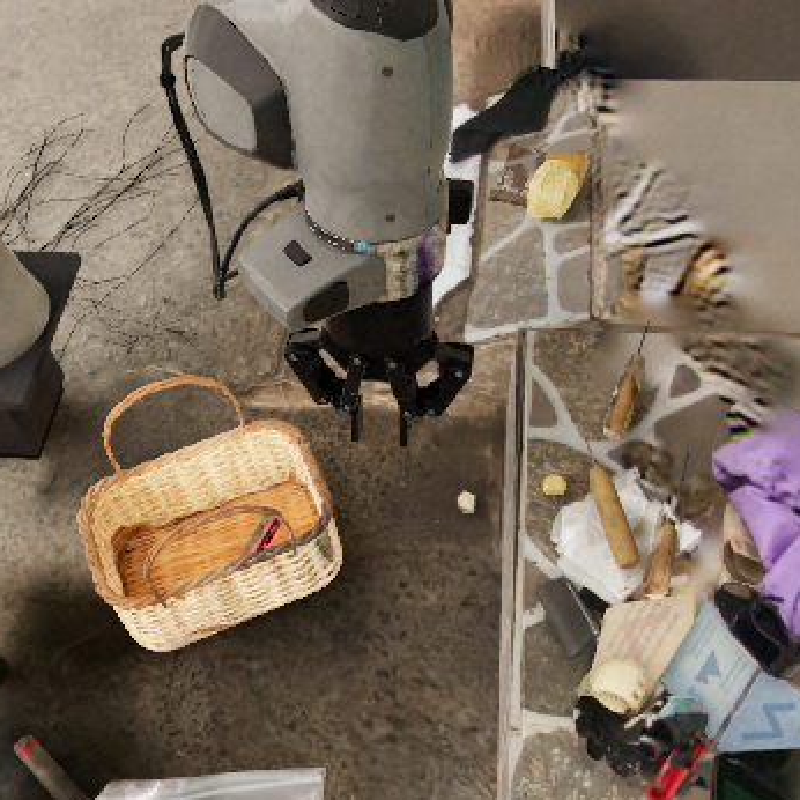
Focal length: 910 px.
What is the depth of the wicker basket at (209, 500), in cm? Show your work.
True span ≈ 25.6 cm
Edge pixels: (148, 384), (246, 619)
Span in the image = √((246 − 148)² + (619 − 384)²) = 255 px
Depth = focal length × true span ÷ span in the image = 910 × 25.6 ÷ 255 = 91.4 cm
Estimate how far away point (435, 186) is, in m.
0.523
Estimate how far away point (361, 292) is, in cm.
54.8
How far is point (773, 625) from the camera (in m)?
0.707
